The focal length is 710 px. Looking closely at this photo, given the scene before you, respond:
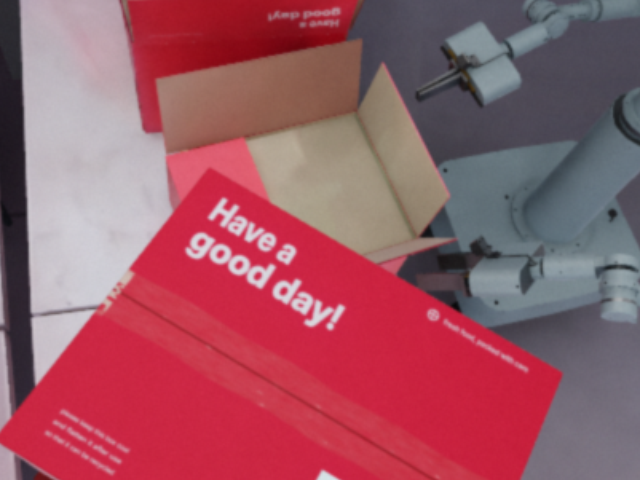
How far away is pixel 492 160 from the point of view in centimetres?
216.8

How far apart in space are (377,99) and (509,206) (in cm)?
86.3

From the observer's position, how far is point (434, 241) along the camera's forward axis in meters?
1.25

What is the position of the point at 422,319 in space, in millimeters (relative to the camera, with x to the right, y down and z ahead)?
(98, 76, 677)

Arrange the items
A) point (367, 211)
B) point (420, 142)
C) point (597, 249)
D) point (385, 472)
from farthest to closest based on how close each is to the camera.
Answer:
point (597, 249)
point (367, 211)
point (420, 142)
point (385, 472)

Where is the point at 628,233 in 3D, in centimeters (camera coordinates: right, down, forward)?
(93.3, -2.0, 212.7)

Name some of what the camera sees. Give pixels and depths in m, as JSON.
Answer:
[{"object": "red box", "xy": [331, 426], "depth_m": 0.621}]

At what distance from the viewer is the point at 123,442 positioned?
591 millimetres

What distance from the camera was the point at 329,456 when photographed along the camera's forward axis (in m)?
0.61

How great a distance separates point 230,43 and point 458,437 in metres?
0.96

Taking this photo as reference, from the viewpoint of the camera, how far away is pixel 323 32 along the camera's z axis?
4.525 feet

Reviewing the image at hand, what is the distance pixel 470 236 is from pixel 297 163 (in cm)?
80.1

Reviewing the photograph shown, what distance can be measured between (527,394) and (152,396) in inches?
13.45

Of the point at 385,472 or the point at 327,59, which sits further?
the point at 327,59

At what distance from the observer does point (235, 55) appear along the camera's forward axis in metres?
1.40

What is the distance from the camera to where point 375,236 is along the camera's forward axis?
1365mm

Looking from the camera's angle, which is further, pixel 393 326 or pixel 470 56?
pixel 470 56

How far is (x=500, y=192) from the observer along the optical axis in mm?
2122
